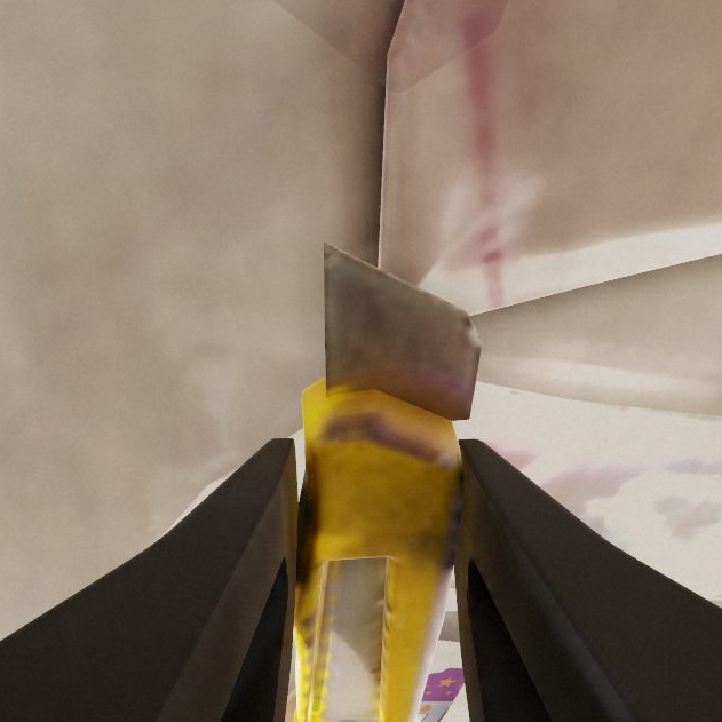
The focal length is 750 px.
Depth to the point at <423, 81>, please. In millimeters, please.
Approximately 95 mm.
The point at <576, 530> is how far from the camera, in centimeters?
I'd say 6 cm.
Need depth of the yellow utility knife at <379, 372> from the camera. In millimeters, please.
The yellow utility knife at <379, 372> sits about 81 mm away.
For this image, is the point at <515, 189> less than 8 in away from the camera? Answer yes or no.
Yes
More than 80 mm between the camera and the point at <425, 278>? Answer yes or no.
Yes
